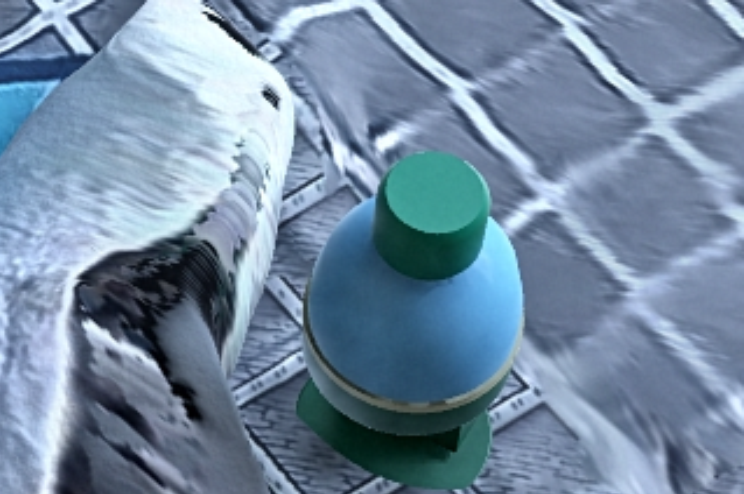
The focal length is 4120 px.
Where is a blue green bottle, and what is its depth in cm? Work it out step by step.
Pixel: (402, 357)
Edges: (303, 325), (513, 363)
Size in the image = sqrt((513 - 303)^2 + (363 - 325)^2) = 213 px
Real size ≈ 5.4 cm
Depth = focal length * real size / size in the image = 4120 * 5.4 / 213 = 104.5 cm
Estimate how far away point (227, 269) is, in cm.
109.7
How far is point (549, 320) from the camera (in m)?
1.127
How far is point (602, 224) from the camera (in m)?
1.143
